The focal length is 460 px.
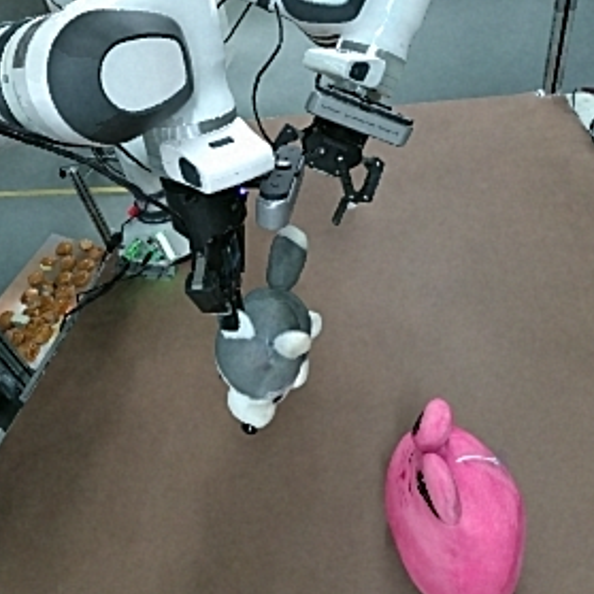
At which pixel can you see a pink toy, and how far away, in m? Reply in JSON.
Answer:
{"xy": [426, 486], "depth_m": 0.576}

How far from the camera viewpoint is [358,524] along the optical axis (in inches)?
29.38

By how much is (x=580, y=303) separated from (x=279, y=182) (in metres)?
0.75

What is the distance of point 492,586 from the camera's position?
0.61 meters

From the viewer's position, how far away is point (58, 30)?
0.23 metres

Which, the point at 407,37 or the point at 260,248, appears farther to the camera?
the point at 260,248

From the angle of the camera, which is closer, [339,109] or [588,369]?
[339,109]

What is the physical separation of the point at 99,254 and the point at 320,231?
144.5cm

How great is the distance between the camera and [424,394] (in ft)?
2.78

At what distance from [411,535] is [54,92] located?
0.61 meters

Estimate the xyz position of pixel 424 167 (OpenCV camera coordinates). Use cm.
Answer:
(32.3, -38.0, 122.4)

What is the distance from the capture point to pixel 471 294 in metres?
0.96

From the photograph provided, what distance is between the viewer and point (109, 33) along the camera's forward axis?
23.4 cm

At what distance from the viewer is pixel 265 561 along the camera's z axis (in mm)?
730

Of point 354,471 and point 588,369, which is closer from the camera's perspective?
point 354,471

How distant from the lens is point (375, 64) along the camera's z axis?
1.622 feet

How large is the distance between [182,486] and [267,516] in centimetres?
14.2

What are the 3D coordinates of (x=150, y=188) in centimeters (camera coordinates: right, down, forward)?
(-33.4, -25.8, 93.7)
